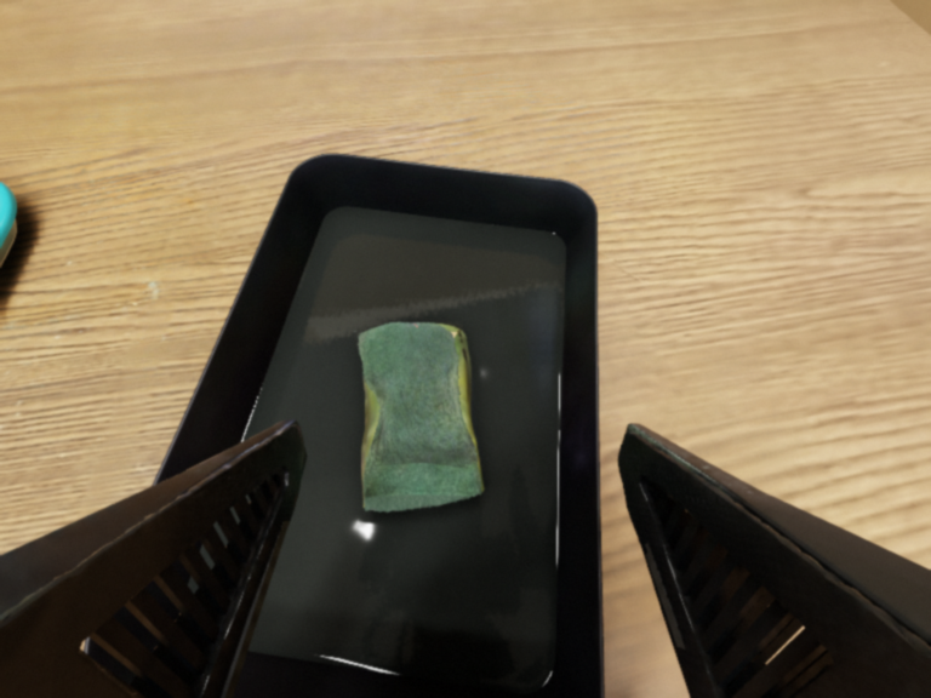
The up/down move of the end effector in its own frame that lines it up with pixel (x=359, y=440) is 6.1 cm down.
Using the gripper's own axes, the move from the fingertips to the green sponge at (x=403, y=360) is 3.1 cm to the left, 1.9 cm down and 7.4 cm forward.
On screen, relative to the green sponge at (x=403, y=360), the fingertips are lower.
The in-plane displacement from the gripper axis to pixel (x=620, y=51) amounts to 14.9 cm to the right and 15.8 cm up.
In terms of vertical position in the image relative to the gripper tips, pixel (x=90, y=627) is further down.
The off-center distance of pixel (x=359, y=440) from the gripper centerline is 5.6 cm to the left.
